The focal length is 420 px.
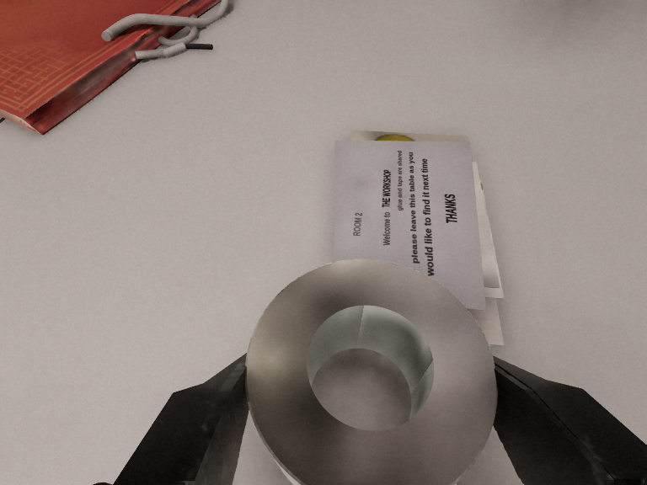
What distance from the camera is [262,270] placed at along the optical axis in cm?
21.1

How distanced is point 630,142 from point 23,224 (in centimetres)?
36.4

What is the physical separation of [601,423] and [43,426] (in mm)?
194

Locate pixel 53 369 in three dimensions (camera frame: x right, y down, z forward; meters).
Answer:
(-0.119, 0.056, 0.183)

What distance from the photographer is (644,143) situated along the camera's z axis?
0.862 ft

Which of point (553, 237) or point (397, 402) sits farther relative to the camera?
point (553, 237)

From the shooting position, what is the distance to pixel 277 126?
0.896 ft

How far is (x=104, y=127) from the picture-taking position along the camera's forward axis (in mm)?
273

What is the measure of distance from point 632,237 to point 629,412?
9.6 centimetres

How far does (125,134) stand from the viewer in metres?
0.270

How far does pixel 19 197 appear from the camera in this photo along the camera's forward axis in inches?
9.43

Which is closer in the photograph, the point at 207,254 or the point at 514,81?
the point at 207,254

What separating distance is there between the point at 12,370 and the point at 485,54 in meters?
0.356

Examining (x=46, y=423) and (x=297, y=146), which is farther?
(x=297, y=146)

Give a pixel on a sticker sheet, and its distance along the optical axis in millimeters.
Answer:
(499, 293), 191 millimeters

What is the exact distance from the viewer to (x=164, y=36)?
12.90 inches

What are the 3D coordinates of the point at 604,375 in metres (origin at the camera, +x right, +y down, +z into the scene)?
(0.122, 0.058, 0.181)

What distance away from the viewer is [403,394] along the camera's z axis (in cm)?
17.7
